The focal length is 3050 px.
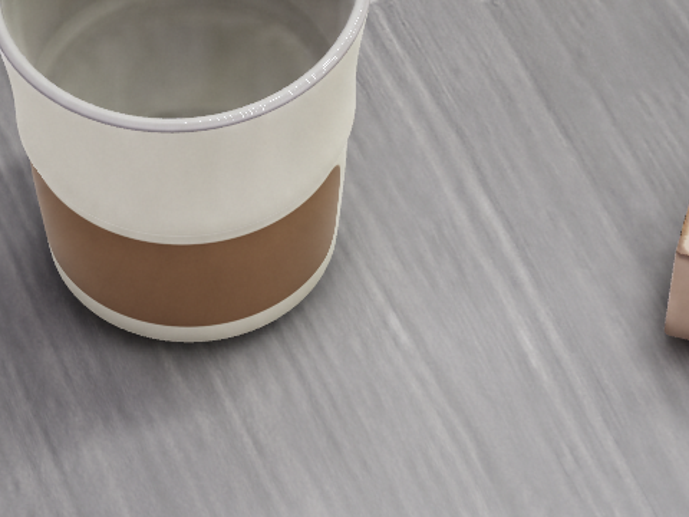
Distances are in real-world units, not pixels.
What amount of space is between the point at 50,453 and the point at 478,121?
5.14 inches

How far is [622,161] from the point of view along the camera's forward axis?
0.693 meters

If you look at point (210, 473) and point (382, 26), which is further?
point (382, 26)

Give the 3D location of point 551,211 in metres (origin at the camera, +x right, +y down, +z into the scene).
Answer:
(0.047, -0.010, 0.684)

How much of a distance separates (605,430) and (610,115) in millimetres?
88

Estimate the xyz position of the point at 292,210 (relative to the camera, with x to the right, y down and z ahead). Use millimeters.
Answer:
(-11, -10, 634)

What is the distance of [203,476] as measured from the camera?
2.103 feet

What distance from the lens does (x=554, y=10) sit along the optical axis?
72.1cm

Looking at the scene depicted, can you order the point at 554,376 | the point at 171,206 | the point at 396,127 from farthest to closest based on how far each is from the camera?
the point at 396,127, the point at 554,376, the point at 171,206

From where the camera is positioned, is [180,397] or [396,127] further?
[396,127]

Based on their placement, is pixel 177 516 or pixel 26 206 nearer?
pixel 177 516

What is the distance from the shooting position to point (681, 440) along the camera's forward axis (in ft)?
2.122

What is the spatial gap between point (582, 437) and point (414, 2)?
0.423 ft

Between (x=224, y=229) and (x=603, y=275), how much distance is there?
0.317 feet

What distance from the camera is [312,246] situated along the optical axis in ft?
2.138

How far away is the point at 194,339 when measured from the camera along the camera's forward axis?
658mm

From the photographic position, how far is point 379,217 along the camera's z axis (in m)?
0.683

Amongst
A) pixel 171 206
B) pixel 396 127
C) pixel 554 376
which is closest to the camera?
pixel 171 206

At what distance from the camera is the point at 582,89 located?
70.6cm

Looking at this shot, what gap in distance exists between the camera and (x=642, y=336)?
0.663 meters

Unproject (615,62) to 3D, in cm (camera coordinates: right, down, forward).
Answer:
(6.3, -4.6, 71.2)

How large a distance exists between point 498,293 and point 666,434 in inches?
2.00

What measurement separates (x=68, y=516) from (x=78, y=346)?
1.71 inches
